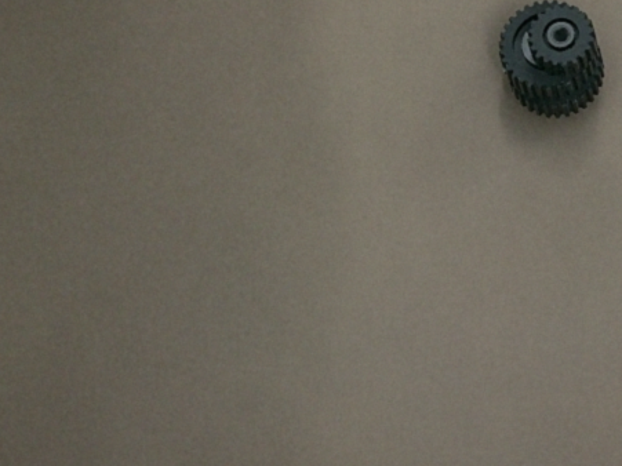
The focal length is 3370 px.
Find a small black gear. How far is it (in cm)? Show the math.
Location: (546, 39)
Edge pixels: (530, 50), (594, 29)
Apparent size = √((594 - 530)² + (50 - 29)²) = 67 px
Physical size ≈ 2.2 cm
Depth = focal length × physical size / apparent size = 3370 × 2.2 / 67 = 110.7 cm
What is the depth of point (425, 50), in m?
1.154
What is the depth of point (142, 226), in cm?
114.6
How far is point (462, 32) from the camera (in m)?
1.154
